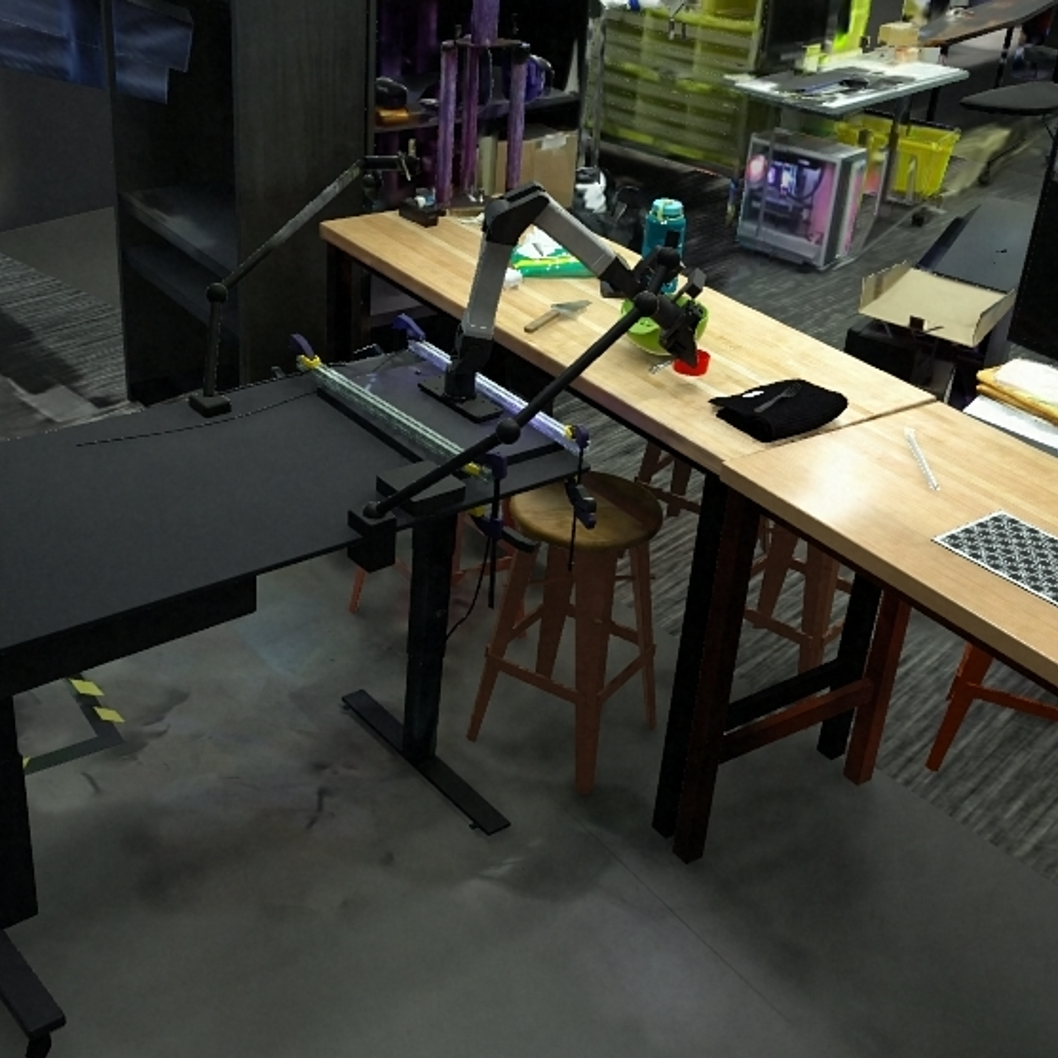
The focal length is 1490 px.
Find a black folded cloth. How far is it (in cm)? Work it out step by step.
Pixel: (787, 422)
Endpoints: (727, 423), (841, 395)
Size in the image = √((841 - 727)² + (423 - 395)²) = 117 px
True size ≈ 23.4 cm
Distance = focal length × true size / size in the image = 1490 × 23.4 / 117 = 298.0 cm
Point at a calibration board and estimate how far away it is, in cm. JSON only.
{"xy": [986, 544], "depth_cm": 254.4}
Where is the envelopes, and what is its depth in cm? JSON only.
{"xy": [1024, 386], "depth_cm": 416.9}
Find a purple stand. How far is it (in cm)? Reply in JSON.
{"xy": [466, 194], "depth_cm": 398.7}
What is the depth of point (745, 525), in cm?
279.1
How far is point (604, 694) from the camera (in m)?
3.31
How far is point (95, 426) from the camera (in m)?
2.84
